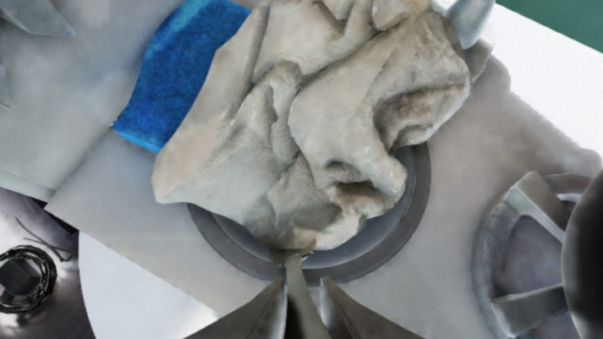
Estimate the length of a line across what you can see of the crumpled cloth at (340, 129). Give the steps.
Physical size ~ 13.8 cm
Opposite edges: (217, 49), (408, 174)
Size in pixels = sqrt((408 - 217)**2 + (174 - 49)**2) = 228 px
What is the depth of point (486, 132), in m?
0.206
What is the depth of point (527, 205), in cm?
17.2
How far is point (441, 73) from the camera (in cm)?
15.1
